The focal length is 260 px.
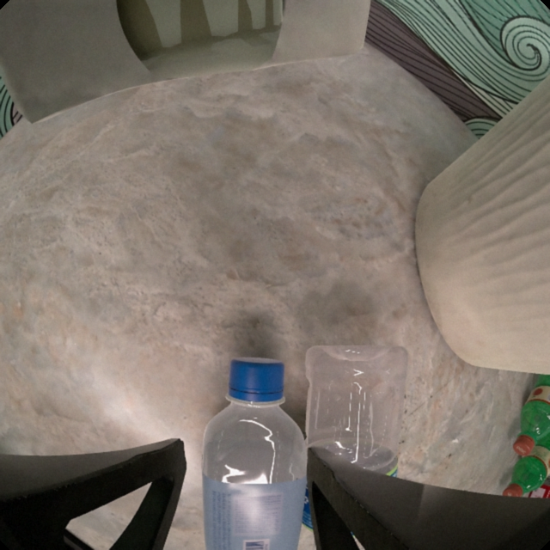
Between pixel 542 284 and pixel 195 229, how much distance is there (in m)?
0.222

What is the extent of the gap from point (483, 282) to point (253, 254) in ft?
0.526

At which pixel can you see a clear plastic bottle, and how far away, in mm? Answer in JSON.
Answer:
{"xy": [234, 450], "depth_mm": 102}

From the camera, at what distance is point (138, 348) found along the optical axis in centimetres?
15.0

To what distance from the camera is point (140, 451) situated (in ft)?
0.163

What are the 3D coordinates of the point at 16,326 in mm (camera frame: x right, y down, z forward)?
(-196, 39, 129)

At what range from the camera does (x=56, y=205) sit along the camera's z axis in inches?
6.04

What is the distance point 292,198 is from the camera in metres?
0.195

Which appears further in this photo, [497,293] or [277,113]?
[277,113]

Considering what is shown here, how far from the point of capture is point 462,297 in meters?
0.158

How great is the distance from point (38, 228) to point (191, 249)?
0.135 meters

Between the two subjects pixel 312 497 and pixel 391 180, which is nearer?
pixel 312 497

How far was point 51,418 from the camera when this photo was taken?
0.122 m

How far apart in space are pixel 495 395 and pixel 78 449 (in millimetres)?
405

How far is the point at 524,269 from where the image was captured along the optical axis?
0.338 feet

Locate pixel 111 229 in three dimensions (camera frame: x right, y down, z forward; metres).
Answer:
(-0.117, -0.032, 0.161)

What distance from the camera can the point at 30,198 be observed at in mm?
148

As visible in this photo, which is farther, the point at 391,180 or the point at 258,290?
the point at 391,180
